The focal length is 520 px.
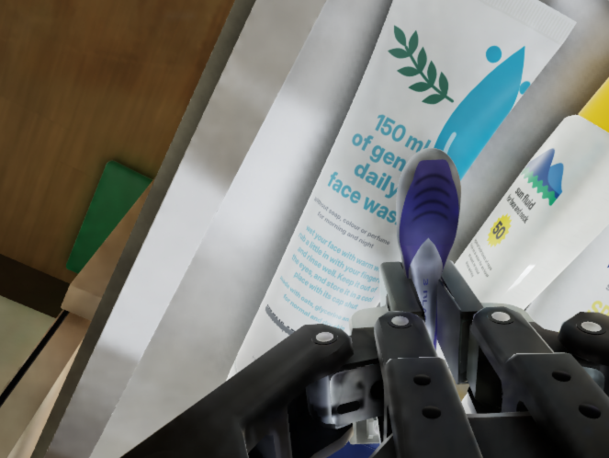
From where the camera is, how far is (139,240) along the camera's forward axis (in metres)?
0.19

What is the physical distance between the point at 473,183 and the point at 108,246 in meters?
0.22

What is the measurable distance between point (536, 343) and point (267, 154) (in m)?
0.12

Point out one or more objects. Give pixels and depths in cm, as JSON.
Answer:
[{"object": "white bottle", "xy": [540, 203], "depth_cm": 17.6}, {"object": "razor", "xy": [434, 209], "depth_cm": 14.1}]

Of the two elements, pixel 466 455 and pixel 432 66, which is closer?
pixel 466 455

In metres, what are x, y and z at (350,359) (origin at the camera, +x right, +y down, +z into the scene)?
(0.010, 0.030, 0.117)

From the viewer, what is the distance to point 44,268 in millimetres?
1043

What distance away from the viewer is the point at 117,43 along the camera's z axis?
2.815ft

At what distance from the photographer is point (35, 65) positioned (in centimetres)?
87.5

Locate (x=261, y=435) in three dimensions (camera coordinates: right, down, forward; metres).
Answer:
(-0.008, 0.039, 0.097)

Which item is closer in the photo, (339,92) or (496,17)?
(496,17)

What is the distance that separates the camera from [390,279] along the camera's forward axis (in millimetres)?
151

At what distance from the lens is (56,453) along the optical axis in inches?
8.00

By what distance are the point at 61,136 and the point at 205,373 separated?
2.668 ft

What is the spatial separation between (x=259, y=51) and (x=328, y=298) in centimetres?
9.2

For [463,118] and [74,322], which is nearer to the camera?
[463,118]

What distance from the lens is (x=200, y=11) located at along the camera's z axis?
83.5 cm

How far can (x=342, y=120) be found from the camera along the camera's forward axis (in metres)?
0.20
